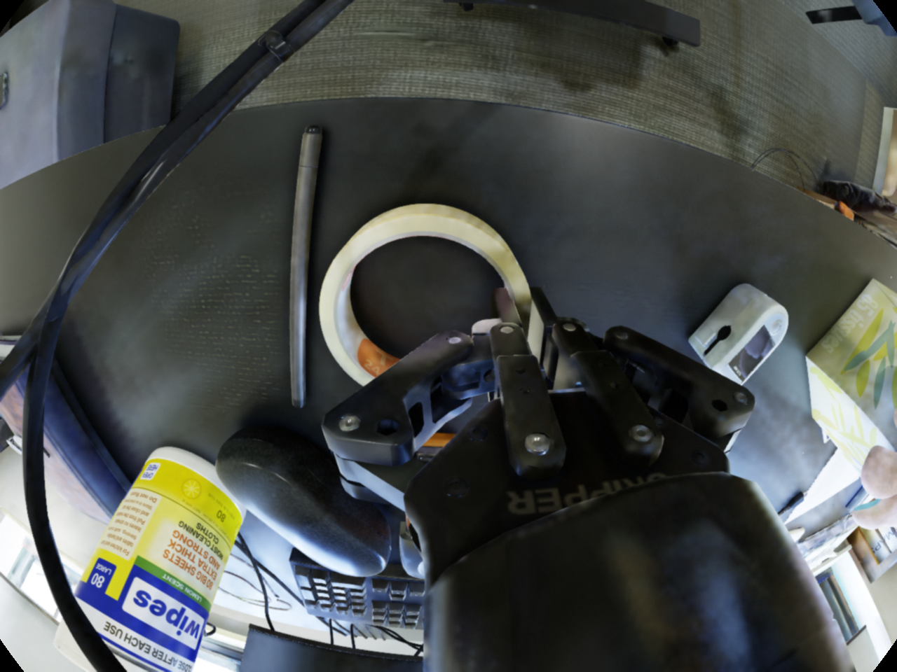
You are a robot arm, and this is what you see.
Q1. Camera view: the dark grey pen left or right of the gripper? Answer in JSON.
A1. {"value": "left"}

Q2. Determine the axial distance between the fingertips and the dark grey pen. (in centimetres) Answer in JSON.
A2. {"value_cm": 0.8}

